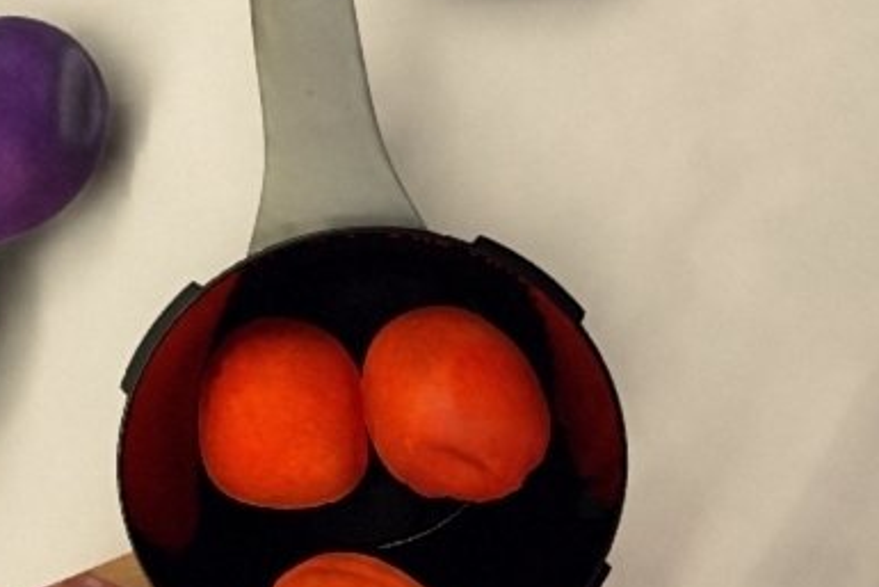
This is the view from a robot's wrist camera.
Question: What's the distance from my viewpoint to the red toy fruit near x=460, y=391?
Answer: Maybe 16.7 cm.

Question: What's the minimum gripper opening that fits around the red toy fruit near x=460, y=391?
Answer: About 5.1 cm, judging by the image.

